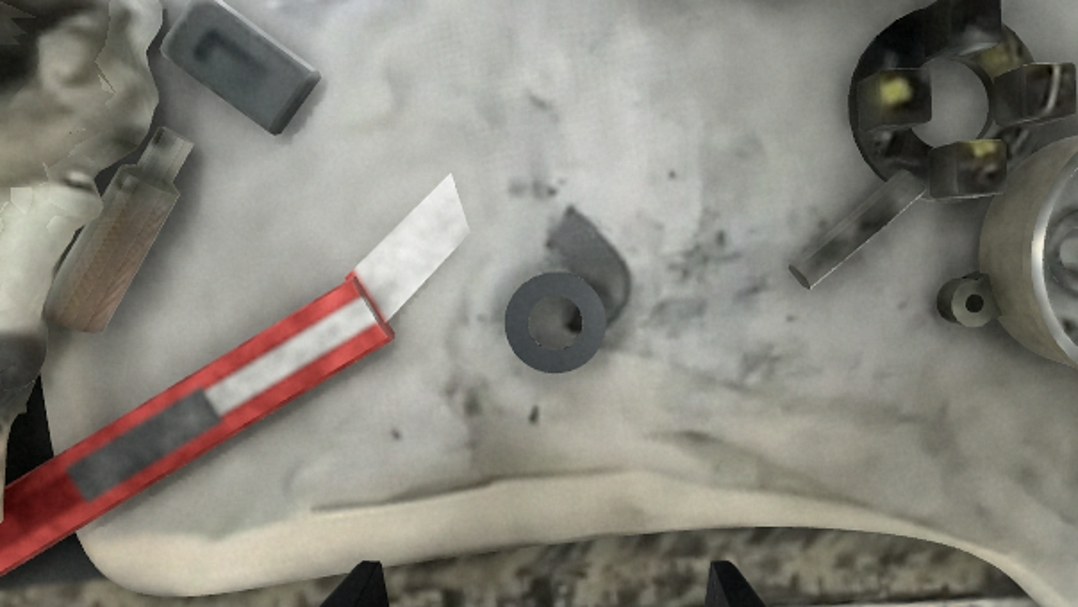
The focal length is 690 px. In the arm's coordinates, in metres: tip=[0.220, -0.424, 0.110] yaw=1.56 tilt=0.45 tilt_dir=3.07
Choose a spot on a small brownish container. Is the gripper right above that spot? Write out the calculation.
Small brownish container: pixel (120, 243)
Going straight down, the gripper lands at: (548, 438)
Gap right in the image ≈ -0.110 m
Gap up in the image ≈ 0.055 m
Image right, in the arm's axes = (cos(yaw), sin(yaw)) = (cos(1.56), sin(1.56)) = (0.011, 1.000)
Image up, in the arm's axes = (-sin(yaw), cos(yaw)) = (-1.000, 0.011)
Move = gap right × image right + gap up × image up = -0.110 × (0.011, 1.000) + 0.055 × (-1.000, 0.011) = (-0.056, -0.109) m
New position = tip + move = (0.220, -0.424) + (-0.056, -0.109) = (0.164, -0.533) m
Length of the move = √((-0.056)² + (-0.109)²) = 0.123 m
Lined up (within 0.02 m)? 0.123 ≥ 0.02, so no
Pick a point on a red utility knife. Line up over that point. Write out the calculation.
Red utility knife: pixel (86, 475)
Going straight down, the gripper lands at: (548, 438)
Gap right in the image ≈ -0.121 m
Gap up in the image ≈ -0.006 m
Image right, in the arm's axes = (cos(yaw), sin(yaw)) = (cos(1.56), sin(1.56)) = (0.011, 1.000)
Image up, in the arm's axes = (-sin(yaw), cos(yaw)) = (-1.000, 0.011)
Move = gap right × image right + gap up × image up = -0.121 × (0.011, 1.000) + (-0.006) × (-1.000, 0.011) = (0.005, -0.121) m
New position = tip + move = (0.220, -0.424) + (0.005, -0.121) = (0.225, -0.545) m
Length of the move = √(0.005² + (-0.121)²) = 0.121 m
Lined up to begin with (within 0.02 m)? 0.121 ≥ 0.02, so no
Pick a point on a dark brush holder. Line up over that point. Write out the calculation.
Dark brush holder: pixel (1002, 145)
Going straight down, the gripper lands at: (548, 438)
Gap right in the image ≈ 0.117 m
Gap up in the image ≈ 0.080 m
Image right, in the arm's axes = (cos(yaw), sin(yaw)) = (cos(1.56), sin(1.56)) = (0.011, 1.000)
Image up, in the arm's axes = (-sin(yaw), cos(yaw)) = (-1.000, 0.011)
Move = gap right × image right + gap up × image up = 0.117 × (0.011, 1.000) + 0.080 × (-1.000, 0.011) = (-0.079, 0.118) m
New position = tip + move = (0.220, -0.424) + (-0.079, 0.118) = (0.141, -0.306) m
Length of the move = √((-0.079)² + 0.118²) = 0.142 m
Lined up to begin with (within 0.02 m)? 0.142 ≥ 0.02, so no
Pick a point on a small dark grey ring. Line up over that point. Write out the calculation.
Small dark grey ring: pixel (597, 322)
Going straight down, the gripper lands at: (548, 438)
Gap right in the image ≈ 0.013 m
Gap up in the image ≈ 0.035 m
Image right, in the arm's axes = (cos(yaw), sin(yaw)) = (cos(1.56), sin(1.56)) = (0.011, 1.000)
Image up, in the arm's axes = (-sin(yaw), cos(yaw)) = (-1.000, 0.011)
Move = gap right × image right + gap up × image up = 0.013 × (0.011, 1.000) + 0.035 × (-1.000, 0.011) = (-0.035, 0.013) m
New position = tip + move = (0.220, -0.424) + (-0.035, 0.013) = (0.185, -0.411) m
Length of the move = √((-0.035)² + 0.013²) = 0.037 m
Lined up to begin with (within 0.02 m)? 0.037 ≥ 0.02, so no
